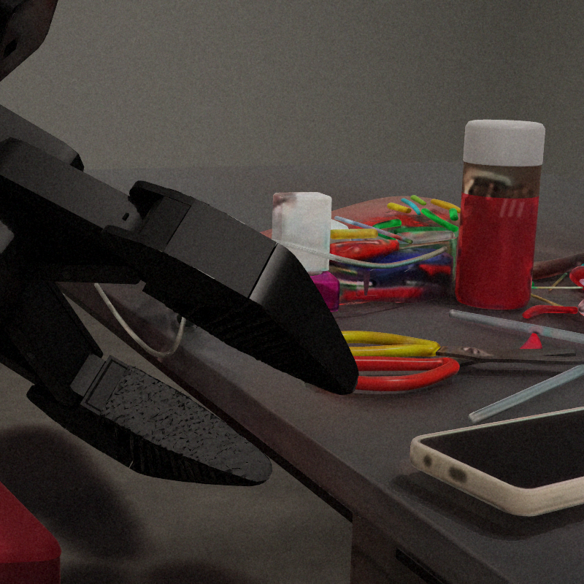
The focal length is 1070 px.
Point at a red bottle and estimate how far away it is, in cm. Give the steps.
Pixel: (513, 197)
Edge pixels: (492, 309), (502, 166)
Size in pixels = √((502 - 492)² + (309 - 166)²) = 143 px
Real size ≈ 12.3 cm
Depth = focal length × real size / size in pixels = 1070 × 12.3 / 143 = 92.0 cm
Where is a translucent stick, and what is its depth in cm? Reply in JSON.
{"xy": [528, 396], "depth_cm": 67.0}
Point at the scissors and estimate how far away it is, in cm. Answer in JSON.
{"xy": [423, 347], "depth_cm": 75.3}
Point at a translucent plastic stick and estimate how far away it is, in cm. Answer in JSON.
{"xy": [553, 332], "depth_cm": 80.7}
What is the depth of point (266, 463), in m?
0.42
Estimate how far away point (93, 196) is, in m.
0.35
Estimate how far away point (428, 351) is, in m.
0.75
